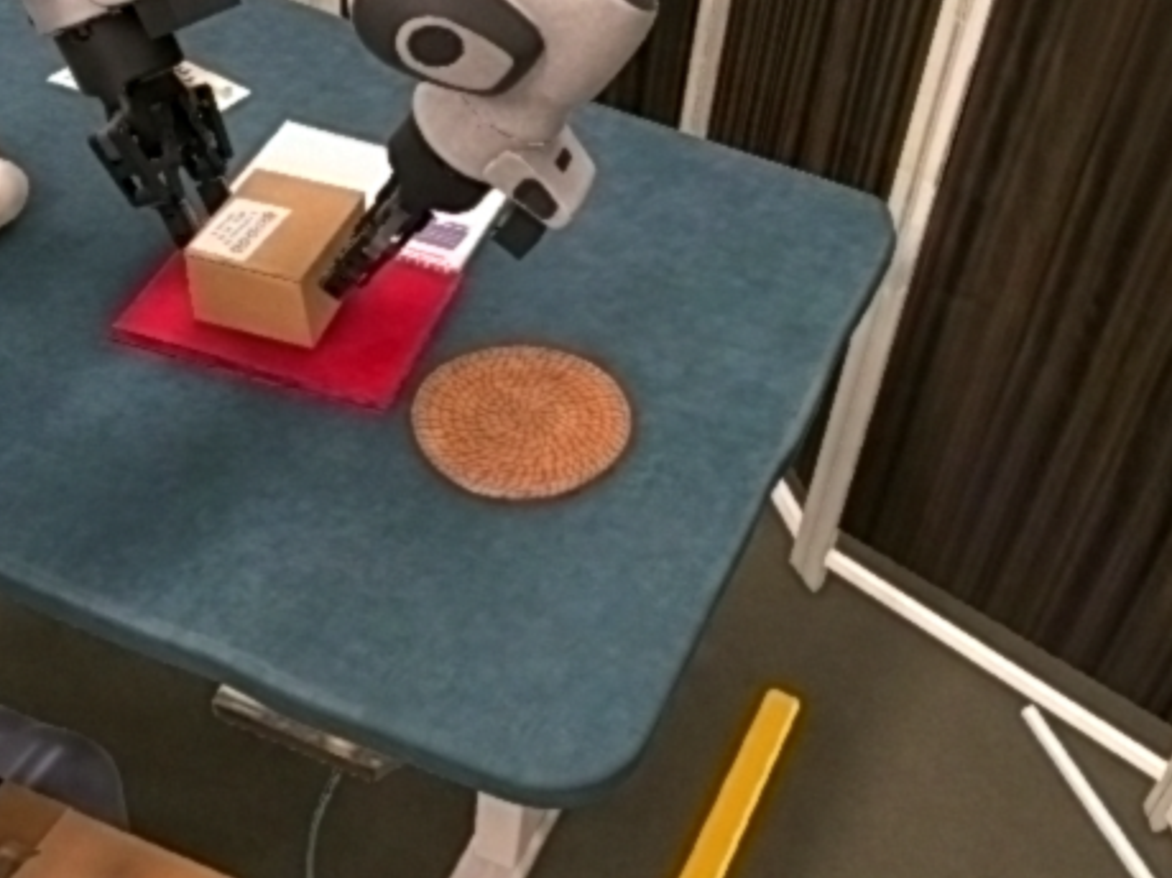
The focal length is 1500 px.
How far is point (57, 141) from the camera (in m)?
1.25
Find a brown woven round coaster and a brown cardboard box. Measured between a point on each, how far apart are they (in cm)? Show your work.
Brown woven round coaster: at (499, 437), depth ~ 107.9 cm
Brown cardboard box: at (292, 233), depth ~ 108.4 cm
Difference across the image ~ 21.0 cm
Depth difference = 108.4 - 107.9 = 0.5 cm
Total distance = sqrt(difference across the image**2 + depth difference**2) = sqrt(21.0**2 + 0.5**2) = 21.0 cm
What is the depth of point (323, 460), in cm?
104.1
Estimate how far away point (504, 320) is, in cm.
118.4
